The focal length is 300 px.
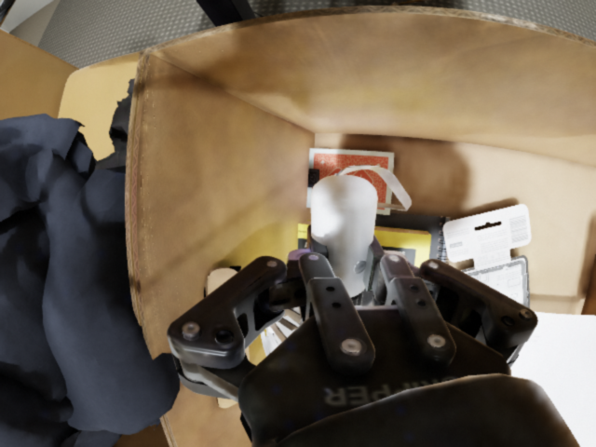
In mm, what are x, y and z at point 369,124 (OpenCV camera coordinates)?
(64, -88, 249)

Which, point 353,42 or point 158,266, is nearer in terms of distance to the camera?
point 353,42

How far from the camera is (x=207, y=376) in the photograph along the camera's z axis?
3.08 inches

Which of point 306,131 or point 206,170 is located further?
point 306,131

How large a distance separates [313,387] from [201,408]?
0.124 m

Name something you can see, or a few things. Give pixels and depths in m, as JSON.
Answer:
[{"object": "folding umbrella", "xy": [347, 249], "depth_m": 0.139}, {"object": "blister pack", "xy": [493, 244], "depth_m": 0.262}]

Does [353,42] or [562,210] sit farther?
[562,210]

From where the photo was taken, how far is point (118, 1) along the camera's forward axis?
985 millimetres

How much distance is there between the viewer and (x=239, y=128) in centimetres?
17.1

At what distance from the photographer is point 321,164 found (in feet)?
1.033

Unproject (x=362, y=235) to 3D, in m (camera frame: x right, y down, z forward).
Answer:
(0.031, 0.005, 0.137)

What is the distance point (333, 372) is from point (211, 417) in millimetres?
140

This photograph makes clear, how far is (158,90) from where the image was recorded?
4.03 inches

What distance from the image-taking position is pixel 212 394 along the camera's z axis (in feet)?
0.276

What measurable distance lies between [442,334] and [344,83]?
12.0cm

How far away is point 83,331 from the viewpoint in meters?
0.092

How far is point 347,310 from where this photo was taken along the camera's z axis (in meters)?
0.086

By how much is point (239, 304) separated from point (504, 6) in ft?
4.170
